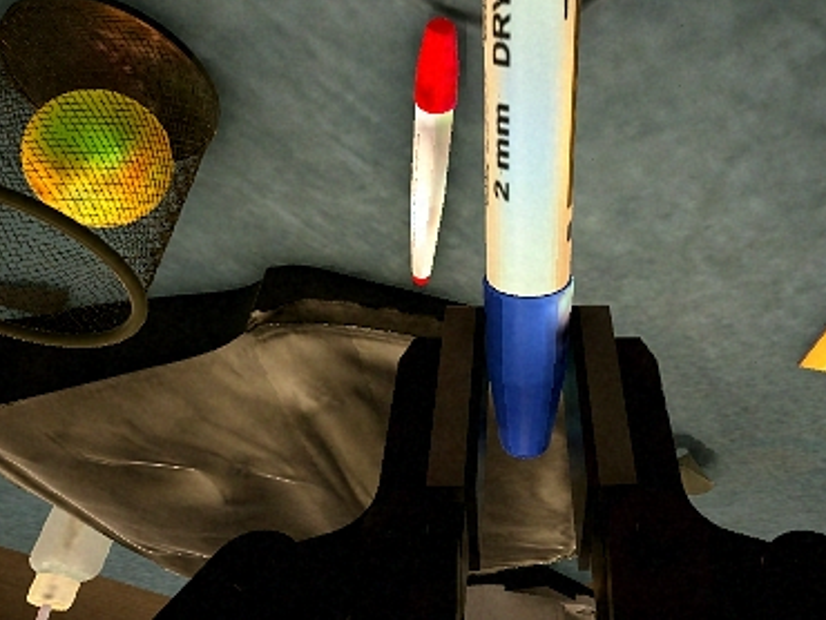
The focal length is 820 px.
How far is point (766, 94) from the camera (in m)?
0.287
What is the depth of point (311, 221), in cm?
37.3
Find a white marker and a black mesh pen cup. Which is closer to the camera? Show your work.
White marker: pixel (521, 110), depth ≈ 11.1 cm
Black mesh pen cup: pixel (83, 18), depth ≈ 27.5 cm
Compare the depths: 11.1 < 27.5
Closer to the camera: white marker
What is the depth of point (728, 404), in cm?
46.9
